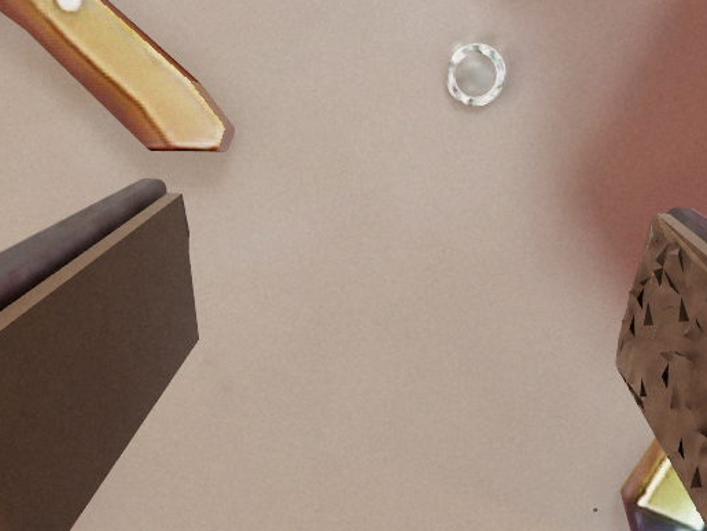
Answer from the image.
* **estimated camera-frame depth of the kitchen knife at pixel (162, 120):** 219 millimeters
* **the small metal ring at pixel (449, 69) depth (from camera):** 218 millimeters
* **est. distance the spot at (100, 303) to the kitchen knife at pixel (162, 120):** 171 millimeters
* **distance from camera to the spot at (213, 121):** 217 millimeters
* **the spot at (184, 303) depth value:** 87 millimeters
